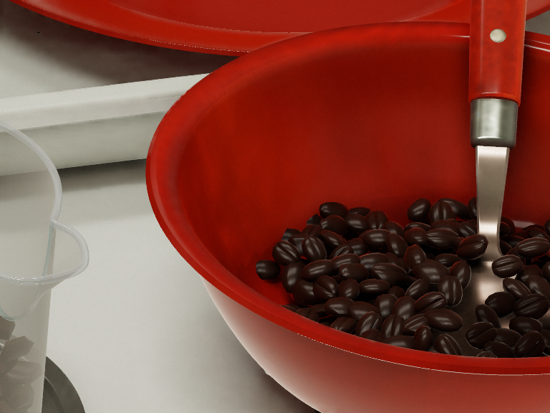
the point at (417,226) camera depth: 21 in
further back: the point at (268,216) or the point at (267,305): the point at (268,216)
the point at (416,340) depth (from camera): 19 in
